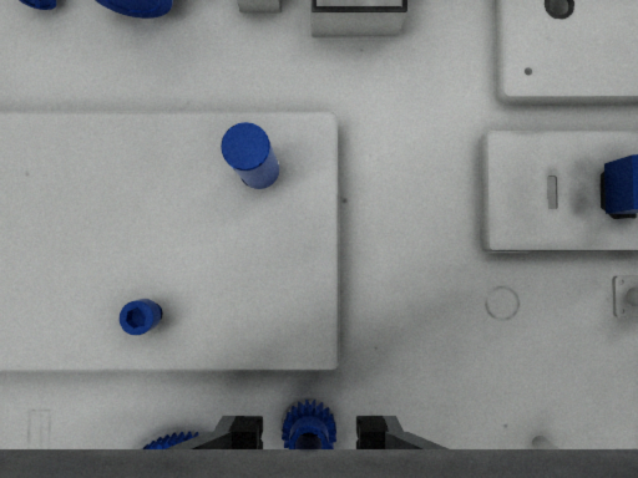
Operator: Camera distance of the blue cylinder peg seen at (254, 158)?
Robot: around 141 millimeters
Operator: Camera distance of the small blue cylinder seen at (150, 311)?
Robot: around 160 millimeters
Operator: Camera distance of the spot at pixel (573, 184)?
Robot: around 182 millimeters
